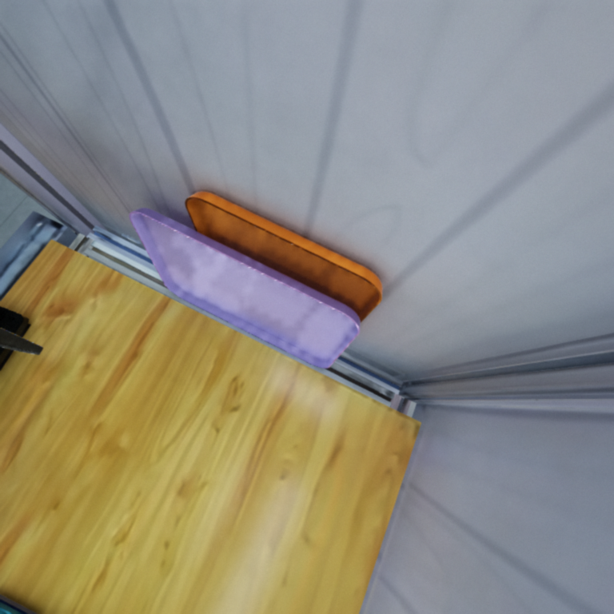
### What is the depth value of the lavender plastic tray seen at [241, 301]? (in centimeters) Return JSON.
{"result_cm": 46.5}

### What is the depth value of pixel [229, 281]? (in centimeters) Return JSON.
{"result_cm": 42.3}

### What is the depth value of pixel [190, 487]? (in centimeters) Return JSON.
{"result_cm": 44.3}

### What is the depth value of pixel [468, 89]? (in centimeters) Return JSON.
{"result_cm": 13.0}

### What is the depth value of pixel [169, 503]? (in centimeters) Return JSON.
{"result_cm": 43.6}

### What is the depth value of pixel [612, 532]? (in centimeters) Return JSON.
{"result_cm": 20.9}

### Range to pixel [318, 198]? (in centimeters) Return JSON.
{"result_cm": 23.7}

